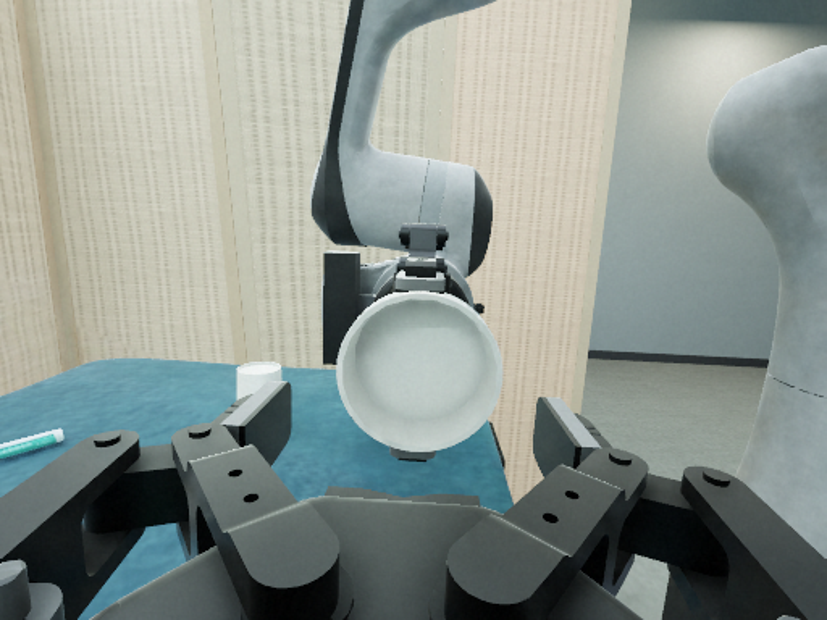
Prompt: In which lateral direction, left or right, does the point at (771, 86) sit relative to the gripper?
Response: right

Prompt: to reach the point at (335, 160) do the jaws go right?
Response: No.

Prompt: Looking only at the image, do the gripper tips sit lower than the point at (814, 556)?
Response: No.

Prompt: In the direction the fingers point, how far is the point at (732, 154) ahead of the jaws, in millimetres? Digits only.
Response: 214

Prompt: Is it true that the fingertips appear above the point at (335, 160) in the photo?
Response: No.

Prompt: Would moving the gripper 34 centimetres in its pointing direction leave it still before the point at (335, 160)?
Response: No.

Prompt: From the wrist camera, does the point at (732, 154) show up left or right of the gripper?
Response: right

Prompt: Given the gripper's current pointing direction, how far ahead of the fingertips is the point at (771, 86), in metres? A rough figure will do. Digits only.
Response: 0.20

